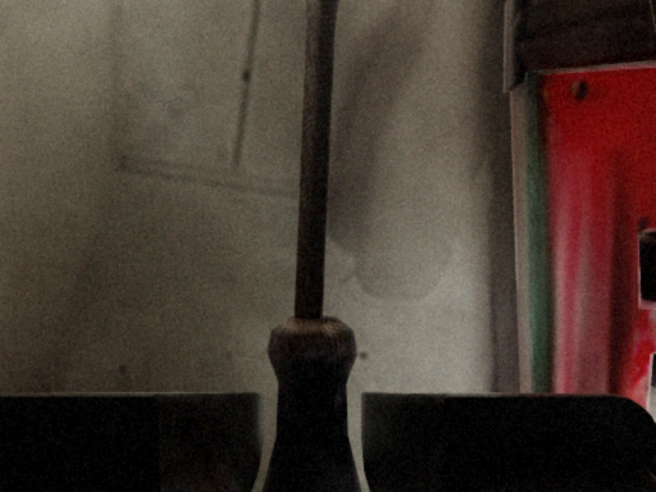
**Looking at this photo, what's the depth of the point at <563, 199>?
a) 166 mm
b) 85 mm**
a)

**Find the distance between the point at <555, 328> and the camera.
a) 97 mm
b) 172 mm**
b)

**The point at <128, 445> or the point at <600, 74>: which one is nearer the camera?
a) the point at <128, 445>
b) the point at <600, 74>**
a)

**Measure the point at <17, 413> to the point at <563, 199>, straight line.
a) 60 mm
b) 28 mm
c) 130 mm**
c)

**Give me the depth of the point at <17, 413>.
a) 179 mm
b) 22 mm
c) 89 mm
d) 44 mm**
c)

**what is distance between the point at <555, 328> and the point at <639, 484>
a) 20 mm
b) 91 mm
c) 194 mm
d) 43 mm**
b)

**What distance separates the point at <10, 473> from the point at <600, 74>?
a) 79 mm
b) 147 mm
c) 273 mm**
b)

